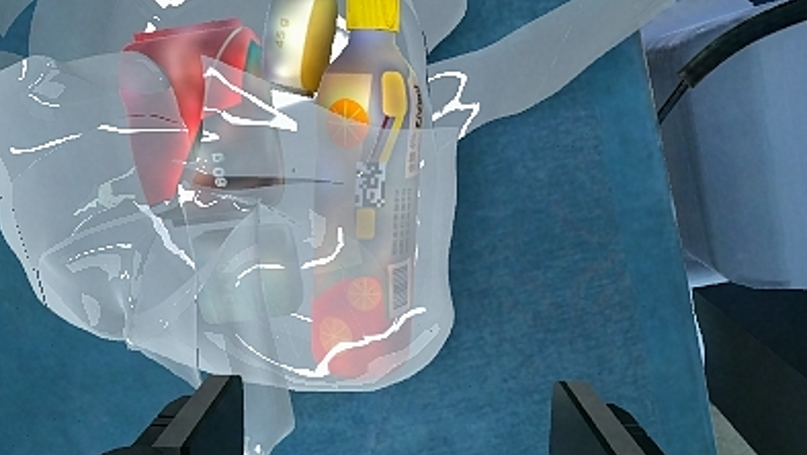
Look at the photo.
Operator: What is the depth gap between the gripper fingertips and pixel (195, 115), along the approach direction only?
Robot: 0.202 metres
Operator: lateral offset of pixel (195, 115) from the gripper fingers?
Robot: left by 0.108 metres
